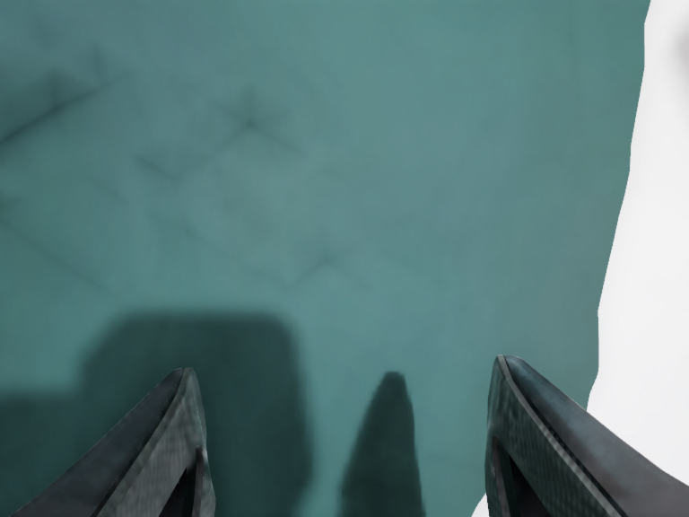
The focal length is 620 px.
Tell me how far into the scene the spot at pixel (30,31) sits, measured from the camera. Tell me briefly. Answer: I'd estimate 0.143 m.
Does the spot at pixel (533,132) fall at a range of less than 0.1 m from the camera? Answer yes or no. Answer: No.
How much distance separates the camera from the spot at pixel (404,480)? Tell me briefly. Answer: Roughly 0.144 m.
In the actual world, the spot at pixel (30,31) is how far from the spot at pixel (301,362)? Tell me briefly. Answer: Around 0.099 m, point to point.
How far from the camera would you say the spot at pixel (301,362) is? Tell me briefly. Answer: The depth is 0.145 m.
